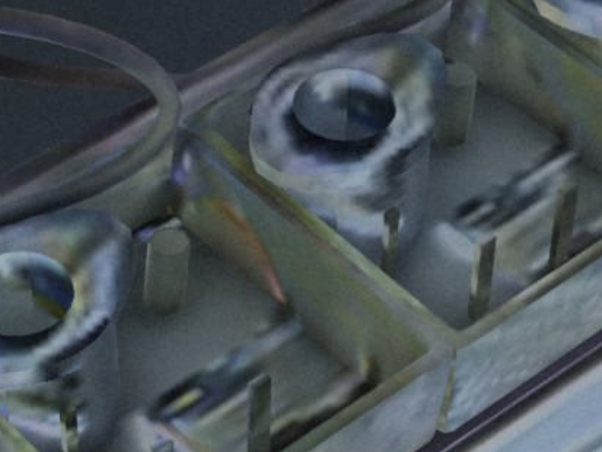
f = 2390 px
- In terms of depth, which comes first from the camera: the spot at pixel [101, 368] or the spot at pixel [582, 115]?
- the spot at pixel [101, 368]
- I'd like the distance from the camera to the spot at pixel [484, 264]. (in cm)
- approximately 29.5 cm
- Work out how far the spot at pixel [454, 296] is from the camera's viewpoint. (in cm)
- approximately 30.4 cm
- Range to the spot at pixel [168, 336] (cm)?
- approximately 29.8 cm
